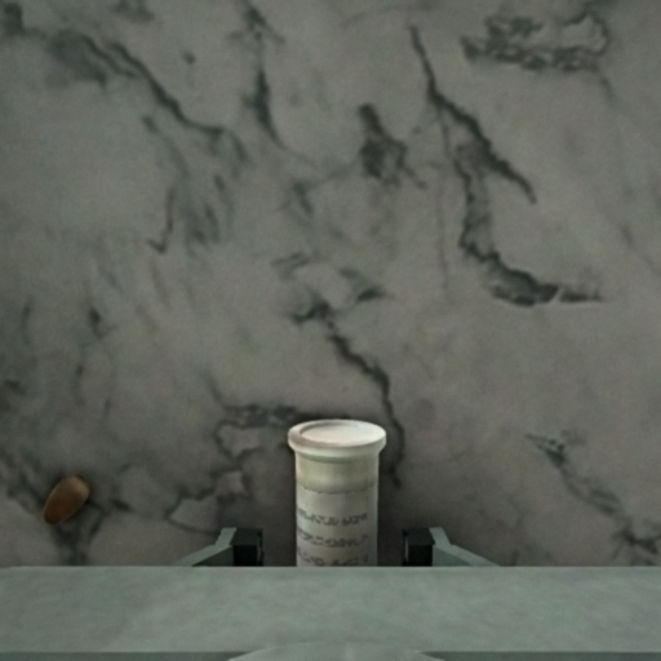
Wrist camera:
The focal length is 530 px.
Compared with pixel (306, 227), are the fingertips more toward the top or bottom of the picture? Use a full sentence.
The fingertips are nearer the bottom of the picture than pixel (306, 227).
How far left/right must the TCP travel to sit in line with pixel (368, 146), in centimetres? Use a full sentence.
In the left-right direction, pixel (368, 146) is displaced from the claw by 1.3 centimeters to the right.
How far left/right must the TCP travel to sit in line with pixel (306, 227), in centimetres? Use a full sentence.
In the left-right direction, pixel (306, 227) is displaced from the claw by 1.0 centimeters to the left.
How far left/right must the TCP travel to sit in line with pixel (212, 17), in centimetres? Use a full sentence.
In the left-right direction, pixel (212, 17) is displaced from the claw by 4.4 centimeters to the left.
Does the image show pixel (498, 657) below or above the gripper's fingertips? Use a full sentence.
Pixel (498, 657) appears below the gripper's fingertips in the image.
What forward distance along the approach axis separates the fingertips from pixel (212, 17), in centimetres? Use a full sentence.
Projected onto the approach axis, the distance from the fingertips to pixel (212, 17) comes to 0.7 centimeters.
